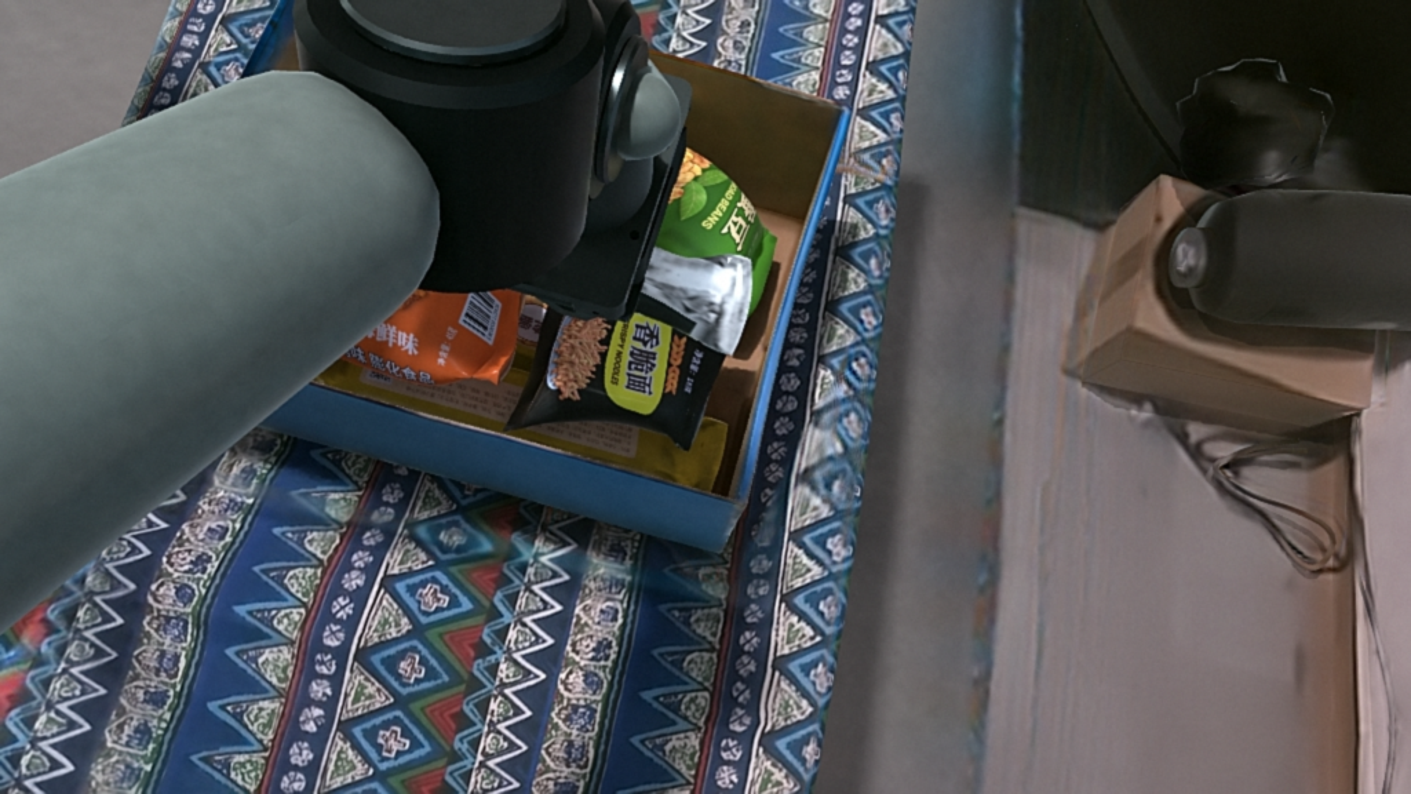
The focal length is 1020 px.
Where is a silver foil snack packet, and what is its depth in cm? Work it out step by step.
Pixel: (692, 298)
Edges: (684, 333), (708, 256)
Span in pixels = √((708 − 684)² + (333 − 256)²) = 81 px
Real span ≈ 3.9 cm
Distance = focal length × real span / span in pixels = 1020 × 3.9 / 81 = 49.1 cm
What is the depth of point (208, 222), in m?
0.17
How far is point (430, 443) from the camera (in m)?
0.52
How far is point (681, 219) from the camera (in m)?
0.56
